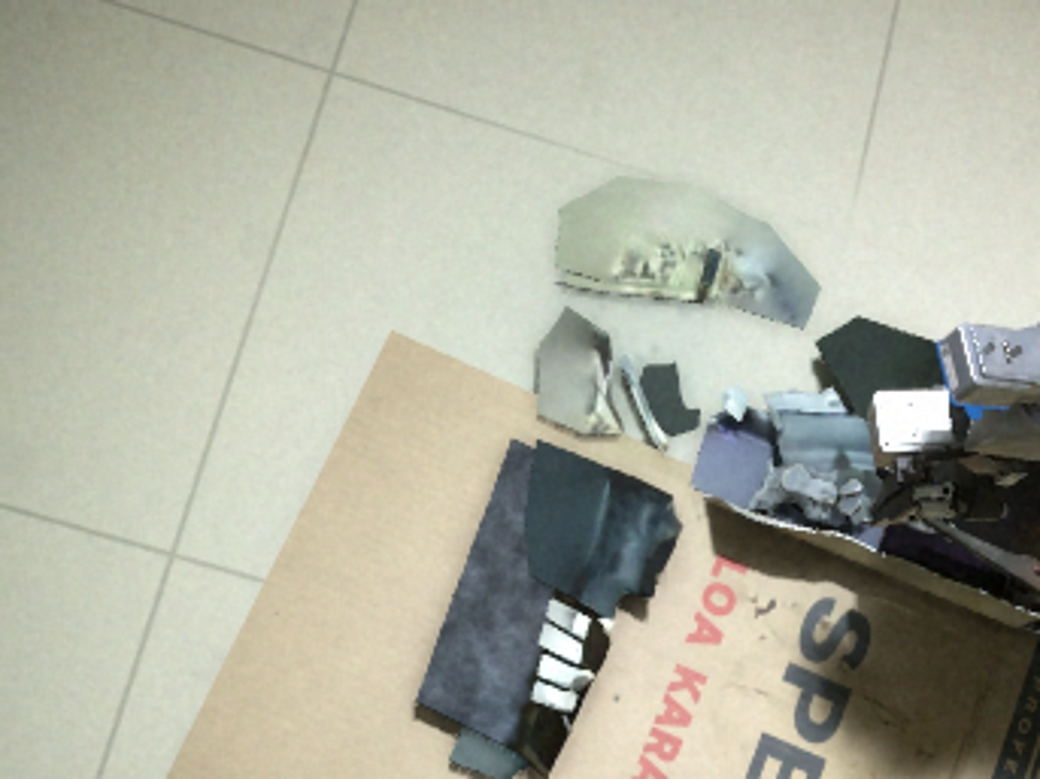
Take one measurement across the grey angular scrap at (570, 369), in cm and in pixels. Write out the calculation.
True span ≈ 5.2 cm
Endpoints: (539, 369), (611, 369)
Apparent span = 611 − 539 = 72 px
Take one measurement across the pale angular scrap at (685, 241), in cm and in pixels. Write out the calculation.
True span ≈ 18.7 cm
Endpoints: (558, 211), (809, 271)
Apparent span = √((809 − 558)² + (271 − 211)²) = 258 px
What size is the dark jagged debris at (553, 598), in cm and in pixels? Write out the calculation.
True span ≈ 22.9 cm
Endpoints: (487, 775), (603, 466)
Apparent span = √((603 − 487)² + (775 − 466)²) = 330 px
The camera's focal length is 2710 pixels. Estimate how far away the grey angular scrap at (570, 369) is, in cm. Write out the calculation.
Depth = focal length × true span ÷ apparent span = 2710 × 5.2 ÷ 72 = 195.7 cm
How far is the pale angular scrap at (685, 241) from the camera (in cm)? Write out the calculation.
Depth = focal length × true span ÷ apparent span = 2710 × 18.7 ÷ 258 = 196.4 cm
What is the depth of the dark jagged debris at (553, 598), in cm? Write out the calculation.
Depth = focal length × true span ÷ apparent span = 2710 × 22.9 ÷ 330 = 188.1 cm
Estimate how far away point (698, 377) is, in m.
1.91
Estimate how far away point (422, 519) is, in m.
1.80
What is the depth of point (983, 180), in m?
2.04
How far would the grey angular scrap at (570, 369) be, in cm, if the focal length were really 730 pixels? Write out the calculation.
Depth = focal length × true span ÷ apparent span = 730 × 5.2 ÷ 72 = 52.7 cm
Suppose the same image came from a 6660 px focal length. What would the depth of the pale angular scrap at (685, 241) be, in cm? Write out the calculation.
Depth = focal length × true span ÷ apparent span = 6660 × 18.7 ÷ 258 = 482.7 cm
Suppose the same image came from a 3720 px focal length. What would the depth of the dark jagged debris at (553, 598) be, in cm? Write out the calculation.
Depth = focal length × true span ÷ apparent span = 3720 × 22.9 ÷ 330 = 258.1 cm
